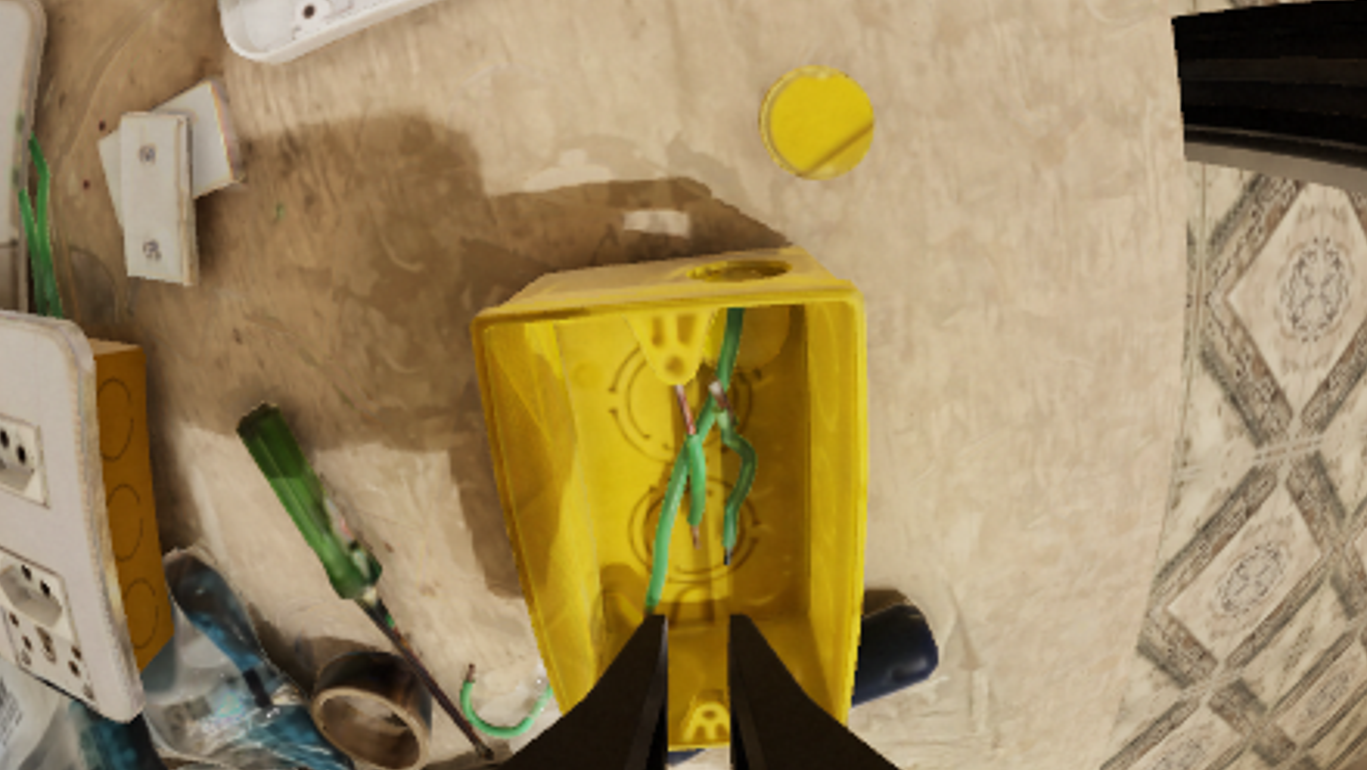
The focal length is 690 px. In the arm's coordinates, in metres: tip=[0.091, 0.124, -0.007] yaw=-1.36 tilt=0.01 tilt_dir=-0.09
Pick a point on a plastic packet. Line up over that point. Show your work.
Plastic packet: at (29, 734)
Where the gripper would land: (697, 489)
Gap right in the picture ≈ -0.285 m
Gap up in the picture ≈ -0.111 m
Picture right, in the arm's axes = (cos(yaw), sin(yaw)) = (cos(-1.36), sin(-1.36)) = (0.209, -0.978)
Picture up, in the arm's axes = (-sin(yaw), cos(yaw)) = (0.978, 0.209)
Move = gap right · picture right + gap up · picture up = -0.285 · (0.209, -0.978) + (-0.111) · (0.978, 0.209) = (-0.168, 0.256) m
Goal = tip + move = (0.091, 0.124) + (-0.168, 0.256) = (-0.077, 0.380) m
Length of the move = √((-0.168)² + 0.256²) = 0.306 m
Lined up already (within 0.02 m)? 0.306 ≥ 0.02, so no
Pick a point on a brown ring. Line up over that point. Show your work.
Brown ring: at (405, 690)
Where the gripper would land: (697, 489)
Gap right in the picture ≈ -0.093 m
Gap up in the picture ≈ -0.074 m
Picture right, in the arm's axes = (cos(yaw), sin(yaw)) = (cos(-1.36), sin(-1.36)) = (0.209, -0.978)
Picture up, in the arm's axes = (-sin(yaw), cos(yaw)) = (0.978, 0.209)
Move = gap right · picture right + gap up · picture up = -0.093 · (0.209, -0.978) + (-0.074) · (0.978, 0.209) = (-0.092, 0.075) m
Goal = tip + move = (0.091, 0.124) + (-0.092, 0.075) = (-0.001, 0.199) m
Length of the move = √((-0.092)² + 0.075²) = 0.119 m
Lined up already (within 0.02 m)? 0.119 ≥ 0.02, so no
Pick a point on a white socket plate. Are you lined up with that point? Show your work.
White socket plate: at (41, 420)
Where the gripper would land: (697, 489)
Gap right in the picture ≈ -0.170 m
Gap up in the picture ≈ 0.032 m
Picture right, in the arm's axes = (cos(yaw), sin(yaw)) = (cos(-1.36), sin(-1.36)) = (0.209, -0.978)
Picture up, in the arm's axes = (-sin(yaw), cos(yaw)) = (0.978, 0.209)
Move = gap right · picture right + gap up · picture up = -0.170 · (0.209, -0.978) + 0.032 · (0.978, 0.209) = (-0.004, 0.173) m
Goal = tip + move = (0.091, 0.124) + (-0.004, 0.173) = (0.087, 0.297) m
Length of the move = √((-0.004)² + 0.173²) = 0.173 m
Lined up (within 0.02 m)? 0.173 ≥ 0.02, so no
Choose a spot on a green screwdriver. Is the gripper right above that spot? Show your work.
Green screwdriver: at (361, 569)
Where the gripper would land: (697, 489)
Gap right in the picture ≈ -0.094 m
Gap up in the picture ≈ -0.027 m
Picture right, in the arm's axes = (cos(yaw), sin(yaw)) = (cos(-1.36), sin(-1.36)) = (0.209, -0.978)
Picture up, in the arm's axes = (-sin(yaw), cos(yaw)) = (0.978, 0.209)
Move = gap right · picture right + gap up · picture up = -0.094 · (0.209, -0.978) + (-0.027) · (0.978, 0.209) = (-0.046, 0.086) m
Goal = tip + move = (0.091, 0.124) + (-0.046, 0.086) = (0.045, 0.210) m
Length of the move = √((-0.046)² + 0.086²) = 0.098 m
Lined up (within 0.02 m)? 0.098 ≥ 0.02, so no
